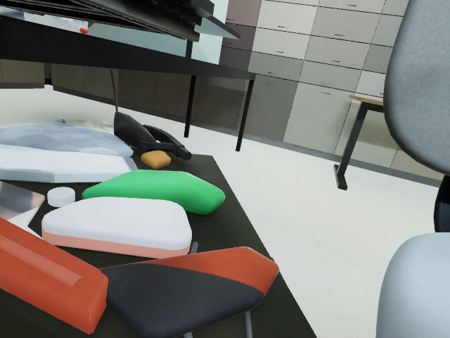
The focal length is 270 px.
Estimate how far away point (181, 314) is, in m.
0.09
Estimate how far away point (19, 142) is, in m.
0.20
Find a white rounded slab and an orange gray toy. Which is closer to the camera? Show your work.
White rounded slab: pixel (161, 218), depth ~ 14.0 cm
Orange gray toy: pixel (223, 285), depth ~ 10.6 cm
Comparison: 10.6 < 14.0
Closer to the camera: orange gray toy
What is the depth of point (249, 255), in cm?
12.7
